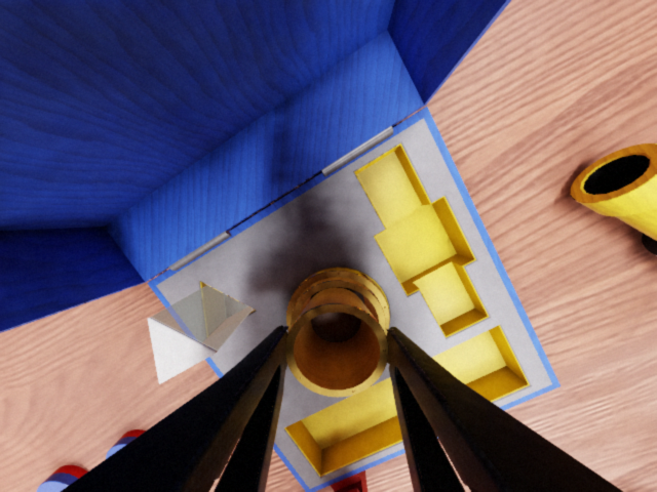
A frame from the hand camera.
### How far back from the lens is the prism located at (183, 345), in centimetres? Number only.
8.1

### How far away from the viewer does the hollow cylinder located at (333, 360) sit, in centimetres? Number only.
9.8

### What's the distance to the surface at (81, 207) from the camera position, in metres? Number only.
0.086

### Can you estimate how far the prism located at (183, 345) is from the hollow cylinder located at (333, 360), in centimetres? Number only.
6.7

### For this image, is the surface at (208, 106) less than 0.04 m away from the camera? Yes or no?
no

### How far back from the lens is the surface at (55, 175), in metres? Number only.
0.066

